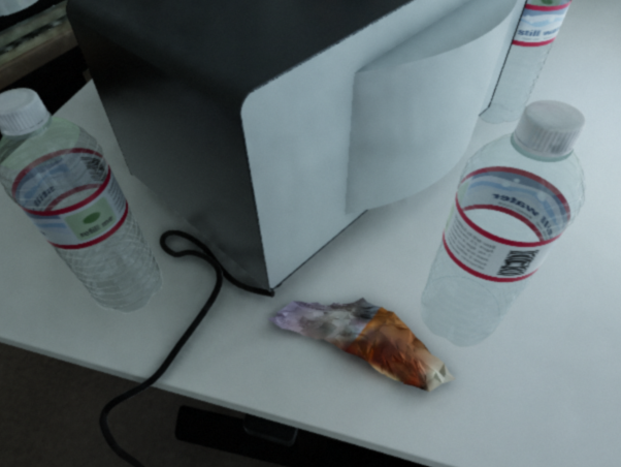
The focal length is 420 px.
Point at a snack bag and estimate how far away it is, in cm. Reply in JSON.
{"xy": [360, 317], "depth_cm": 34.4}
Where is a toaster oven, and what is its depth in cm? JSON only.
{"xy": [333, 86], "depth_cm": 26.4}
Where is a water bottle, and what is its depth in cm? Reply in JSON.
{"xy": [86, 206], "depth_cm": 27.6}
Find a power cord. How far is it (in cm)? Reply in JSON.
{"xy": [208, 255], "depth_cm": 40.6}
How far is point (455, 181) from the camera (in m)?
0.458
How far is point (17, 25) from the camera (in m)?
0.690
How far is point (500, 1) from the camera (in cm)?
32.4
